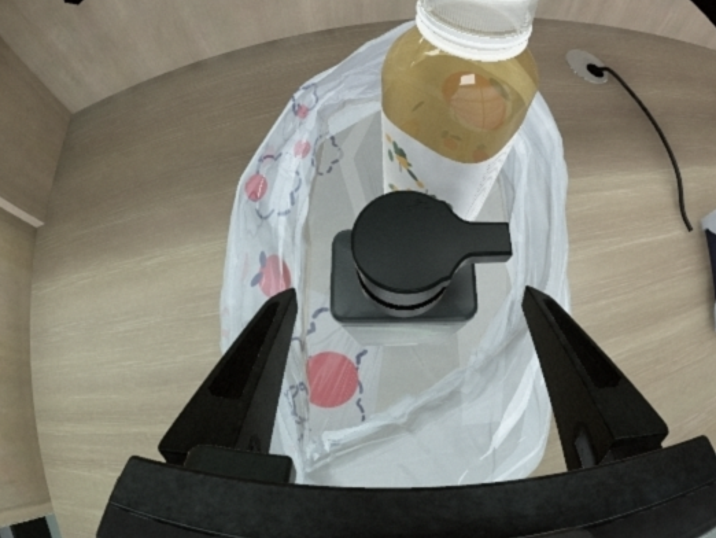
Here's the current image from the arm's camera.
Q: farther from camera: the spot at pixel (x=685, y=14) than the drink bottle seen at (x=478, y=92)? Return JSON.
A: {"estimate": true}
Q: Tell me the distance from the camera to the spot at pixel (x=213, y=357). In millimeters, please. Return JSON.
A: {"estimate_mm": 242}
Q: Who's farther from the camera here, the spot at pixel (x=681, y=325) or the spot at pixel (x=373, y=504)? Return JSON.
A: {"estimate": "spot at pixel (x=681, y=325)"}
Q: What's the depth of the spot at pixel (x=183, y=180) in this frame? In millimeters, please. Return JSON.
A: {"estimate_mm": 287}
